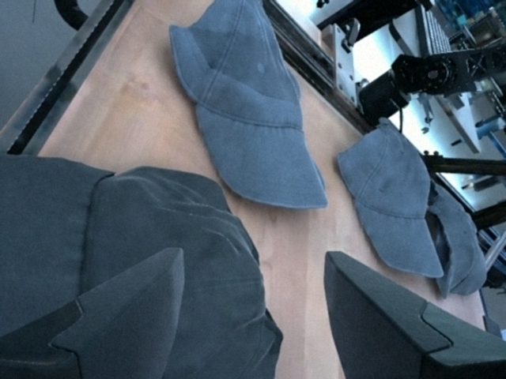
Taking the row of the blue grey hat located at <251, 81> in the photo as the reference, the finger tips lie below it.
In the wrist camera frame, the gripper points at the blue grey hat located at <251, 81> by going up.
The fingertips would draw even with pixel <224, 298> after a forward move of 89 mm.
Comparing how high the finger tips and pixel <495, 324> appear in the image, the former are higher.
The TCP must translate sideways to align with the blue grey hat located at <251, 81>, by 2 mm to the left.
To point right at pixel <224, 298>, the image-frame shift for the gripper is down.
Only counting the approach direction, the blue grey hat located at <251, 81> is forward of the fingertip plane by 269 mm.
